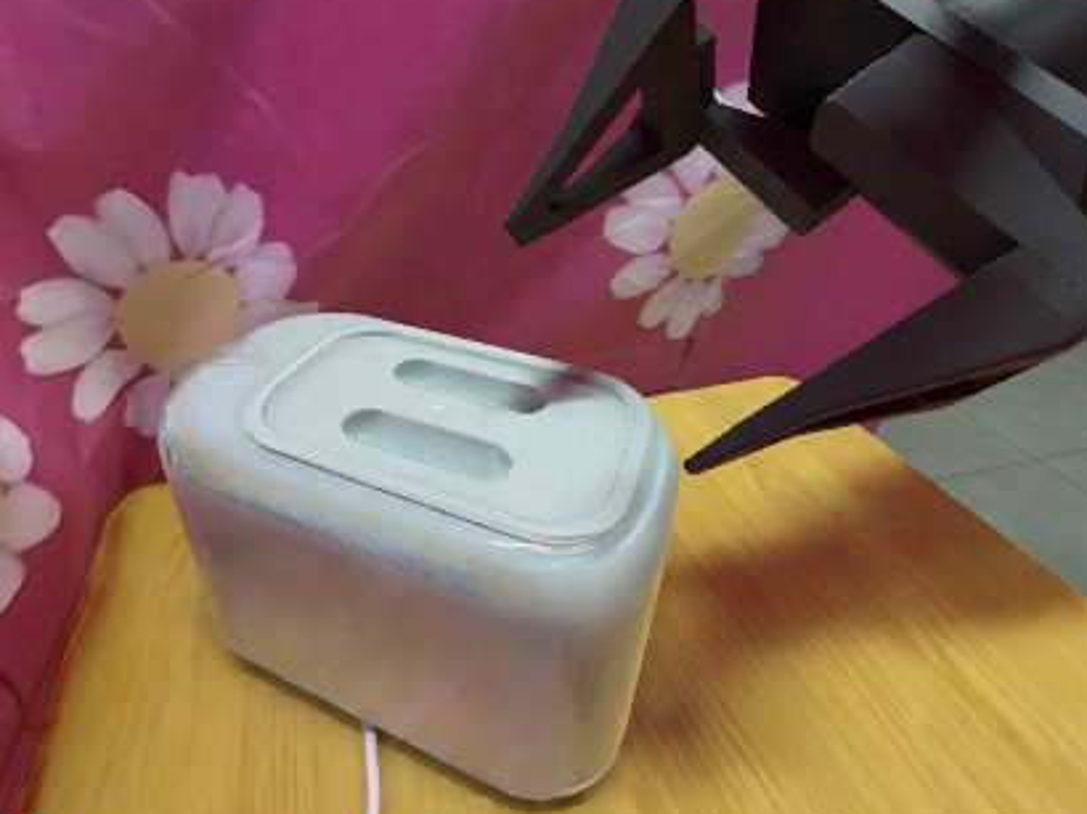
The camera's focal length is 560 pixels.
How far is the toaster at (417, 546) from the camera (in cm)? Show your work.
True size ≈ 19.3 cm
Edge pixels: (162, 460), (649, 624)
Apparent size = √((649 - 162)² + (624 - 460)²) = 514 px
Distance from the camera = focal length · true size / apparent size = 560 · 19.3 / 514 = 21.0 cm
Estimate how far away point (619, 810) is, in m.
0.257
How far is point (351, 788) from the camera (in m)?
0.263
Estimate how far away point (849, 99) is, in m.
0.125
